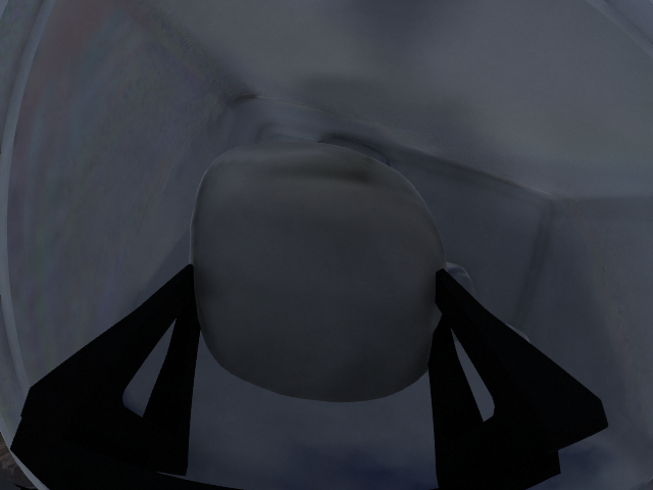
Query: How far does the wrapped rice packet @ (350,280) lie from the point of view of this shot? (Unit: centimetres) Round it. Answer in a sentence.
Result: Seen from the camera, the wrapped rice packet @ (350,280) lies at a depth of 9 cm.
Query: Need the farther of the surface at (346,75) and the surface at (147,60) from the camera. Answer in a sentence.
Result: In terms of distance to the camera, between the surface at (346,75) and the surface at (147,60) the larger belongs to the surface at (346,75).
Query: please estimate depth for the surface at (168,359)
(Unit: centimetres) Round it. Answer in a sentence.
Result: Along the camera's viewing axis, the surface at (168,359) is 10 cm out.
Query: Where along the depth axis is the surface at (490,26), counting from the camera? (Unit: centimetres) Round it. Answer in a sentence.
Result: From the viewpoint of this photo, the surface at (490,26) is 10 cm away.
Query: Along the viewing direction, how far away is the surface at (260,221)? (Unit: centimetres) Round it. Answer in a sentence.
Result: The distance between the lens and the surface at (260,221) is 10 cm.
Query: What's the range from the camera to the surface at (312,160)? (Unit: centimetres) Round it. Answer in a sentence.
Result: Looking through the camera, the surface at (312,160) is about 10 cm away.
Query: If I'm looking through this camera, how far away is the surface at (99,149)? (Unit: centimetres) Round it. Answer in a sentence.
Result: The image puts the surface at (99,149) at a depth of 11 cm.
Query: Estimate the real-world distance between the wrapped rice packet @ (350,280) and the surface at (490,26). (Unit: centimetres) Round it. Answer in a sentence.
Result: From the wrapped rice packet @ (350,280) to the surface at (490,26) it is 12 cm.
